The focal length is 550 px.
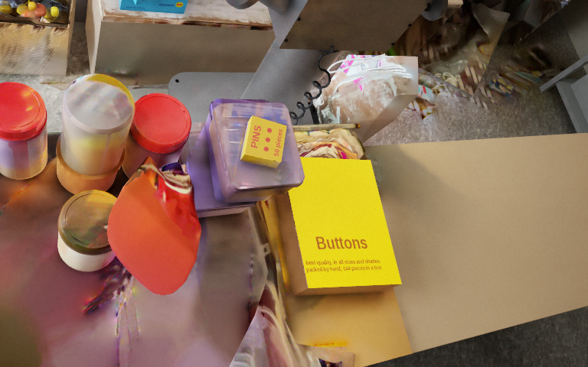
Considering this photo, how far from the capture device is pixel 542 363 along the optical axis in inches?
89.39

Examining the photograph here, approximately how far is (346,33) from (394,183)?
36.4 cm

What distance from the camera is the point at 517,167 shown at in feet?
4.843

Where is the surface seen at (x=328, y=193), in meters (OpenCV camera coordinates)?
(0.069, 0.021, 1.114)

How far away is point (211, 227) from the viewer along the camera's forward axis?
3.502 ft

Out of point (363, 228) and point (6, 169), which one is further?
point (363, 228)

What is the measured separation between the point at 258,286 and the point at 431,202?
0.499 metres

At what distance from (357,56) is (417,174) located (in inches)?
32.91

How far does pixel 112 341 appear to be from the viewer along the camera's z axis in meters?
0.922

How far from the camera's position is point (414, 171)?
1.332 metres

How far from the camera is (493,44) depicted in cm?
266.8

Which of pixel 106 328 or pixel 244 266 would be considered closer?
pixel 106 328

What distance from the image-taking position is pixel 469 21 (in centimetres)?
256.8

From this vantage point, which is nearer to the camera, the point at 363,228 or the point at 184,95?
the point at 363,228

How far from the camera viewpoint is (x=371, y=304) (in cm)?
113.8

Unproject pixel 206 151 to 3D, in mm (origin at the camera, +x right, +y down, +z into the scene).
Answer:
(-168, -61, 1046)

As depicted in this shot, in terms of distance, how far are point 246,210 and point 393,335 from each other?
398mm
